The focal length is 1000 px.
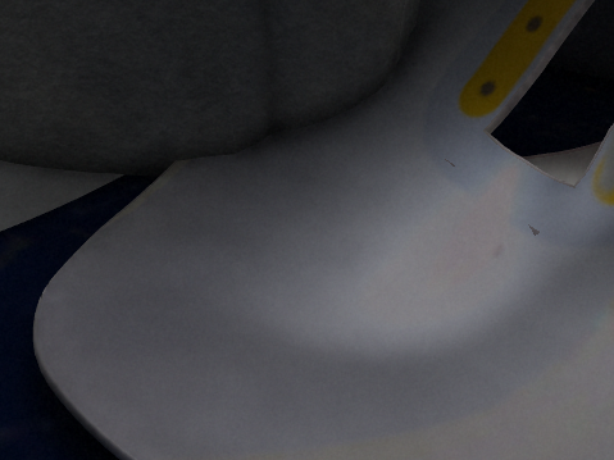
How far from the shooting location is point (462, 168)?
24.9 cm

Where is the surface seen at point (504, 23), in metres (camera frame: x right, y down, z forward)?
(0.052, -0.054, 0.263)

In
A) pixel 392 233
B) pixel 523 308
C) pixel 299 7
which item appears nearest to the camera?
pixel 523 308

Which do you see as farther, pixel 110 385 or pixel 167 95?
pixel 167 95

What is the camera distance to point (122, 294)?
23.2cm

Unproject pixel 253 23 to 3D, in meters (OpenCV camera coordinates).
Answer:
(-0.015, -0.056, 0.270)

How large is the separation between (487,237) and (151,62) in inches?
4.46

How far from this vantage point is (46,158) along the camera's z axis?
0.300 meters

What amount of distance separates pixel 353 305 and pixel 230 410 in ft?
0.141

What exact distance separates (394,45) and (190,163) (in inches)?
2.70

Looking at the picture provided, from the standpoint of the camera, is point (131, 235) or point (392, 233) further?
point (131, 235)

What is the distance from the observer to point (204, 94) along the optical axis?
283 millimetres

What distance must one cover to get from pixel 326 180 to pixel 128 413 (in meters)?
0.097

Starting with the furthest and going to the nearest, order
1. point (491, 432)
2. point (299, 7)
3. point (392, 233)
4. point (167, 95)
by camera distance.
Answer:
point (167, 95)
point (299, 7)
point (392, 233)
point (491, 432)

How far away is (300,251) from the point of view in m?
0.245

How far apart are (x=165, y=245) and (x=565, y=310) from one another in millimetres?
104

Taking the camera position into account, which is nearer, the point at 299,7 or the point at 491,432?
the point at 491,432

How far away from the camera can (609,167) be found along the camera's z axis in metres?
0.219

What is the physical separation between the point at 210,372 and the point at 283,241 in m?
0.053

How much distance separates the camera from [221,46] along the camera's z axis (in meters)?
0.274

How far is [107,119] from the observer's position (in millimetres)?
295

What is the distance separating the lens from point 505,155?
244mm

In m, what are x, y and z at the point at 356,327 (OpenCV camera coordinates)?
(0.011, 0.021, 0.218)
